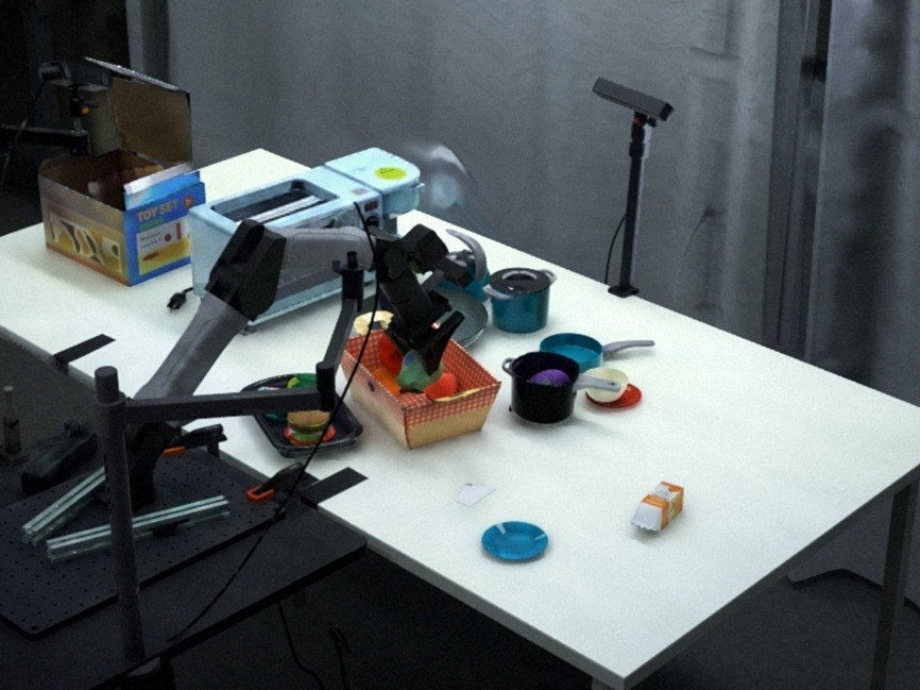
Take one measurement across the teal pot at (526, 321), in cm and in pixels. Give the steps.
Real size: about 11.4 cm
Edges: (490, 312), (550, 296)
Size in the image = sqrt((550 - 490)^2 + (312 - 296)^2) = 62 px
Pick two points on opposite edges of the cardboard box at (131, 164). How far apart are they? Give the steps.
Real size: about 39.3 cm
Edges: (93, 269), (162, 83)
Size in the image = sqrt((162 - 93)^2 + (269 - 83)^2) = 198 px
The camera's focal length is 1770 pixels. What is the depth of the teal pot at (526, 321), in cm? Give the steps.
Depth = focal length * real size / size in the image = 1770 * 11.4 / 62 = 325.5 cm
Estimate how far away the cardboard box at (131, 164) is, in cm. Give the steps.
Depth = focal length * real size / size in the image = 1770 * 39.3 / 198 = 351.3 cm
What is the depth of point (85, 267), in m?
3.516
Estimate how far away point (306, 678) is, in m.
3.584
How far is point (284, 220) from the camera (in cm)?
322.2
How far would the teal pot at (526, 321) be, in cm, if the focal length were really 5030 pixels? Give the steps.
Depth = focal length * real size / size in the image = 5030 * 11.4 / 62 = 924.9 cm
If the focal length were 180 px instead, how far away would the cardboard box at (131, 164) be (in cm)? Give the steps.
Depth = focal length * real size / size in the image = 180 * 39.3 / 198 = 35.7 cm
